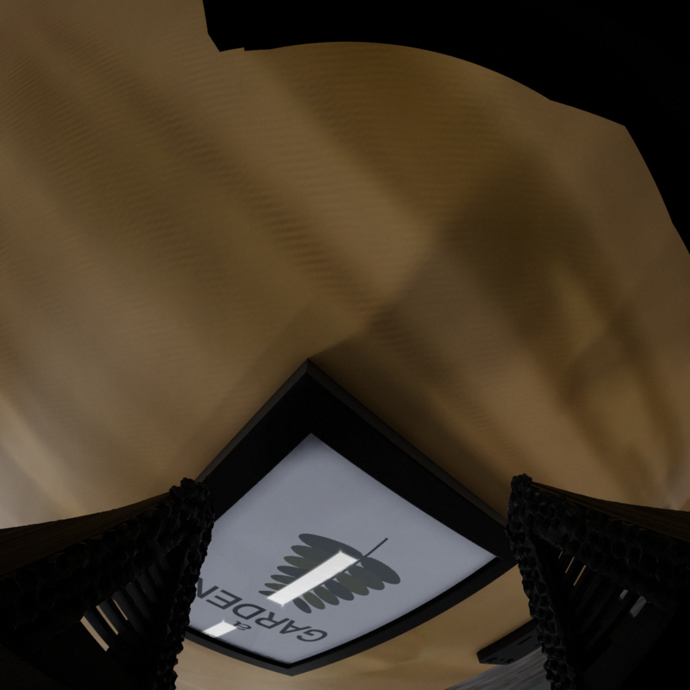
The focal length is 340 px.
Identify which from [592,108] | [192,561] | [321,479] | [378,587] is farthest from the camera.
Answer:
[378,587]

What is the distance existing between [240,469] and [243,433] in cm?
1.3

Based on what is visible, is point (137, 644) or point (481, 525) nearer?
point (137, 644)

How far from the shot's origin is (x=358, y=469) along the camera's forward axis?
0.116m

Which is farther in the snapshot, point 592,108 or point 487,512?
point 487,512

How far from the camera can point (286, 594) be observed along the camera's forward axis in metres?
0.138

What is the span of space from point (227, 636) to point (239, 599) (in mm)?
57

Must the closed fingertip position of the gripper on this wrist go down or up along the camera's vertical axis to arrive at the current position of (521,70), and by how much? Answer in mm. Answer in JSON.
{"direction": "up", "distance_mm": 60}

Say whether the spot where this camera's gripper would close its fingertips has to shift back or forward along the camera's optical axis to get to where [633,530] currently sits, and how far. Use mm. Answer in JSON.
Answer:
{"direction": "back", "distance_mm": 51}

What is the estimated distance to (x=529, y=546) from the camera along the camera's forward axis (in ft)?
0.248

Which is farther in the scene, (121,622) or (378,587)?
(378,587)

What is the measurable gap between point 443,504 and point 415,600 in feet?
0.264

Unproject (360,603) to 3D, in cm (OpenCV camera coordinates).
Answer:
(0.8, 13.4, 14.4)

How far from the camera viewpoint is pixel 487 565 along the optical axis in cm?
14.0

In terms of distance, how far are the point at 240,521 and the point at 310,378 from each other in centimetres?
7.1

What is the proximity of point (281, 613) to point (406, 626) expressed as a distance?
7.2cm

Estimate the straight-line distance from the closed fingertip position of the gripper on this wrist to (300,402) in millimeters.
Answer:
37

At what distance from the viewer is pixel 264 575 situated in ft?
0.435

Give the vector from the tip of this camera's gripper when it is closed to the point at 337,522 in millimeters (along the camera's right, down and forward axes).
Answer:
(-8, 23, 31)

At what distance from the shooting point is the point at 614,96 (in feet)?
0.036

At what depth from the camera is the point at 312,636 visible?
0.505 feet

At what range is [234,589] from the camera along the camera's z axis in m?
0.136

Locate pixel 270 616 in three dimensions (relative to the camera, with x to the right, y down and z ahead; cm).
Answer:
(-4.1, 14.9, 14.5)

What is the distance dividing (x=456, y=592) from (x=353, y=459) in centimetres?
11.2

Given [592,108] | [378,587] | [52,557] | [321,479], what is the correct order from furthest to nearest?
[378,587] > [321,479] > [52,557] > [592,108]

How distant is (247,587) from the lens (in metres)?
0.135

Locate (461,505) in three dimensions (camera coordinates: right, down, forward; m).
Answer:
(0.046, 0.063, 0.120)
